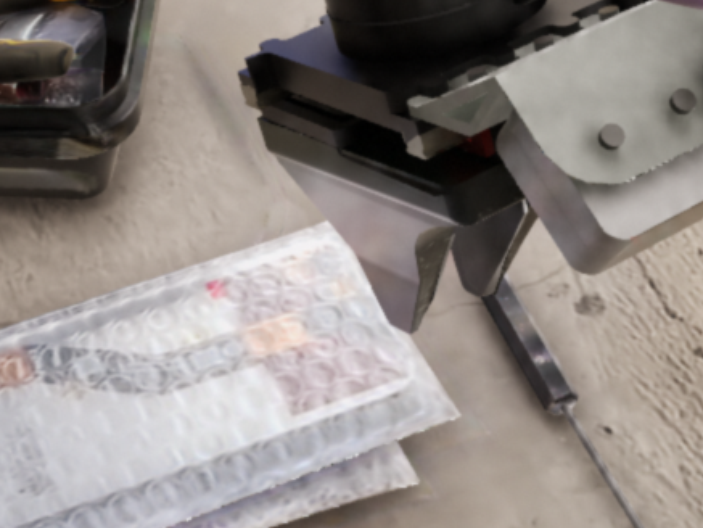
Tell me how far into the scene the dark screwdriver @ (552,374) sits, measured from the camera.
Answer: The depth is 594 millimetres.
Given pixel (597,195) and the bubble wrapped packet @ (176,358), return the one farther from the camera.
Answer: The bubble wrapped packet @ (176,358) is further away.
Estimate how far the bubble wrapped packet @ (176,358) lies from the dark screwdriver @ (552,374) in the physical scene.
Answer: Best guess: 123 millimetres.
is pixel (528,95) closer than 1000 millimetres to the camera
True or false?
Answer: True.
